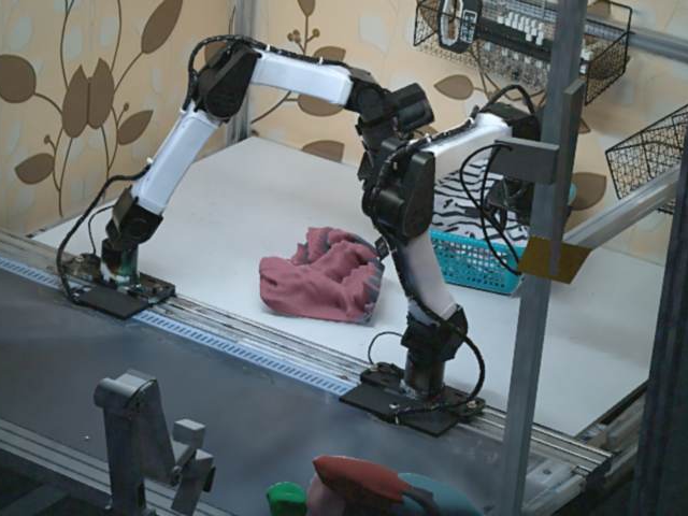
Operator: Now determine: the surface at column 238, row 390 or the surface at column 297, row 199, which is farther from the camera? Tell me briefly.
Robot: The surface at column 297, row 199 is the more distant one.
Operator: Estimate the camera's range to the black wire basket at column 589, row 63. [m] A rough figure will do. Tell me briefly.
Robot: That's 4.1 meters.
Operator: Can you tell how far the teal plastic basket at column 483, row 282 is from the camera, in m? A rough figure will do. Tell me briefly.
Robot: About 4.1 meters.
